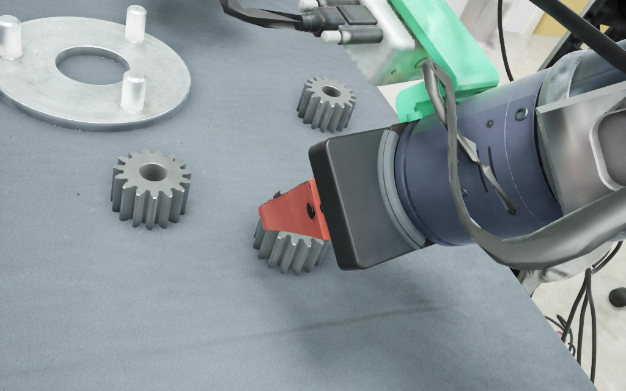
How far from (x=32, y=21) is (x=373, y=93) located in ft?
0.916

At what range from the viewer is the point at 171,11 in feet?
1.730

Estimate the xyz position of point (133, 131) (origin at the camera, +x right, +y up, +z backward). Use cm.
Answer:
(-11.9, 4.3, -38.8)

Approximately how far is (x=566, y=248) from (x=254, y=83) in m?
0.373

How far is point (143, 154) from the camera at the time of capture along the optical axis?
335 mm

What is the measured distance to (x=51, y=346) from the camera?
0.262 meters

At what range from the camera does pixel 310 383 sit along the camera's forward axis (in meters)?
0.286

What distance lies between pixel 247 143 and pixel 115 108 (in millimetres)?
91

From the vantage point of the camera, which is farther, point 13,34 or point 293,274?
point 13,34

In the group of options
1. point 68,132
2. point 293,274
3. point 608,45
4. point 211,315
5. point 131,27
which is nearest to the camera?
point 608,45

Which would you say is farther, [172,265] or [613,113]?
[172,265]

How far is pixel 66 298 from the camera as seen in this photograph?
0.924 ft

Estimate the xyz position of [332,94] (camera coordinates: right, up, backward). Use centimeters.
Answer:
(1.5, 8.0, -46.1)

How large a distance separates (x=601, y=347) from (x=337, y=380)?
1.655 meters

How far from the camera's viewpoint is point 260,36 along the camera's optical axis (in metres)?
0.540

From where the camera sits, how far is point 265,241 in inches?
12.85

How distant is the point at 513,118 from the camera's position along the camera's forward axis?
186 mm
